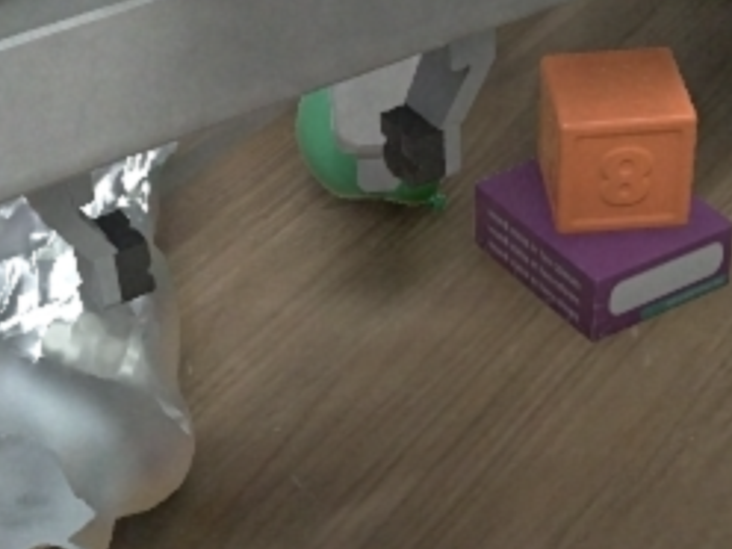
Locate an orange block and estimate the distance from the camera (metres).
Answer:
(621, 134), 0.645 metres

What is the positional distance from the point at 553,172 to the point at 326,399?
13.2 centimetres

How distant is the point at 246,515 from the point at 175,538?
27 mm

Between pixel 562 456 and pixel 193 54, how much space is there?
296 millimetres

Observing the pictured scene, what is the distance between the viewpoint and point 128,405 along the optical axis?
593 millimetres

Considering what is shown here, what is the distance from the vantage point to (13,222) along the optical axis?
0.703m

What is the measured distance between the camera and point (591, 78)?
0.668m

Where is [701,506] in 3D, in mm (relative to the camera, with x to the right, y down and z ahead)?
(119, 82, 596)

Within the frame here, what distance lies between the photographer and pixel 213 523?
604 millimetres

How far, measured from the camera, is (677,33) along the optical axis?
2.833ft

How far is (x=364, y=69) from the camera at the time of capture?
0.402m

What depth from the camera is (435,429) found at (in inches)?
25.05

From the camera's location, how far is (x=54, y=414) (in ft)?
1.831

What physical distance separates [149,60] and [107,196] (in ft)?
1.122

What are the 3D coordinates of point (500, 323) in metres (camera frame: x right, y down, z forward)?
(0.055, 0.020, 0.685)
